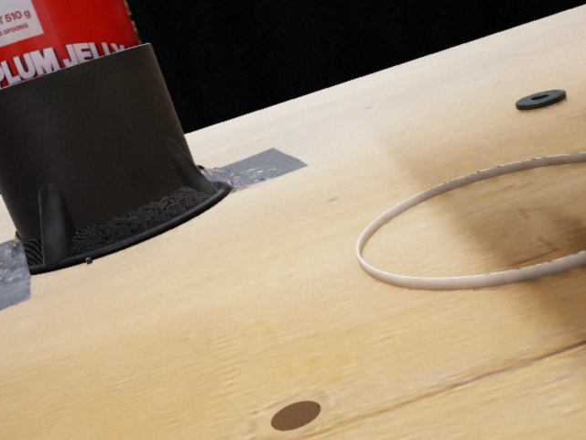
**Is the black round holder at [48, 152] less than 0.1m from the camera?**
No.

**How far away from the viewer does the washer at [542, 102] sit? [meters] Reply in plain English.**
I'd say 0.286m.

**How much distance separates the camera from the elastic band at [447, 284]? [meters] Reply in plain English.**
Roughly 0.158m from the viewpoint.

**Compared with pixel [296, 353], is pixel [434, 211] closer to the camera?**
No.

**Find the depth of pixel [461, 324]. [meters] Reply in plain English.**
Roughly 0.143m.

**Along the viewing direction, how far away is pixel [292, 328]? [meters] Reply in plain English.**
It's about 0.166m away.

